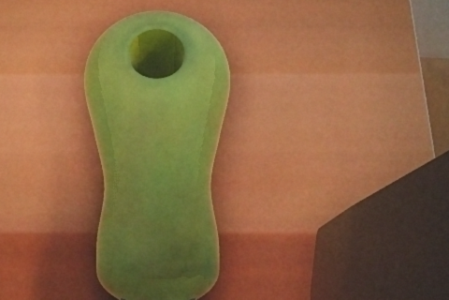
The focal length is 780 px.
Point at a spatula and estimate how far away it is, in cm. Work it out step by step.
Pixel: (157, 198)
Edge pixels: (99, 155), (215, 155)
Span in the image = 215 - 99 = 116 px
Physical span ≈ 1.8 cm
Depth = focal length * physical span / span in the image = 780 * 1.8 / 116 = 12.1 cm
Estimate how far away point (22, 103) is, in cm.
13.6
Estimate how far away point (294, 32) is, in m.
0.141
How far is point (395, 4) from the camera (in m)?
0.143
